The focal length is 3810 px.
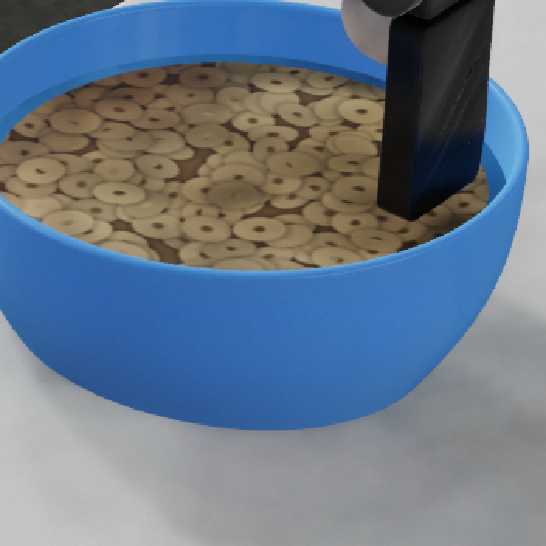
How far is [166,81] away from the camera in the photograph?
0.691 metres

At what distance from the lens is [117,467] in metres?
0.628

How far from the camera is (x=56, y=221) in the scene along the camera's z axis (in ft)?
2.122

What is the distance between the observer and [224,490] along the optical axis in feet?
2.054

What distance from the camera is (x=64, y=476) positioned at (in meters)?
0.625

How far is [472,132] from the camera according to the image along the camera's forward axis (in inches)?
25.50

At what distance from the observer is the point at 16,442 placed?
633 millimetres

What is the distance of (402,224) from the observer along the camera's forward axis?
651mm
